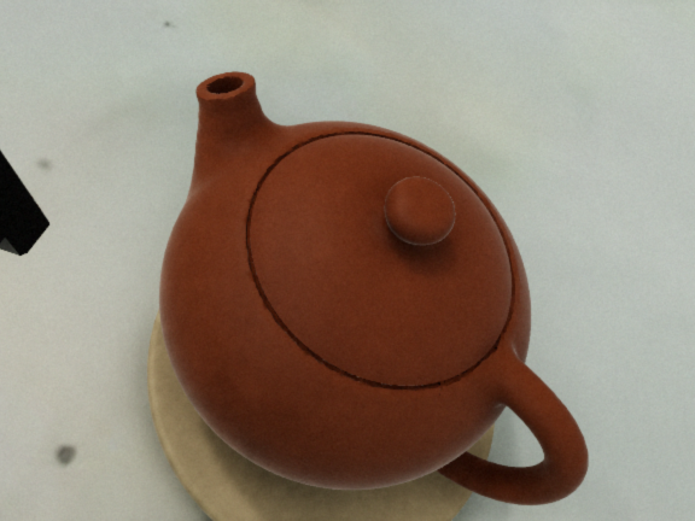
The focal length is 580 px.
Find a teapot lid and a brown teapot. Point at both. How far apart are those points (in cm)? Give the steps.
Teapot lid: pixel (361, 255), depth ≈ 10.7 cm
Brown teapot: pixel (276, 387), depth ≈ 10.6 cm
Gap across the image ≈ 2.9 cm
Depth gap = 10.7 − 10.6 = 0.1 cm
Straight-line distance = √(gap across the image² + depth gap²) = √(2.9² + 0.1²) = 2.9 cm
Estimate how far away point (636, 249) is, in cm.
23.2
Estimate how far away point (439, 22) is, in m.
0.263
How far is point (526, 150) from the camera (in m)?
0.241
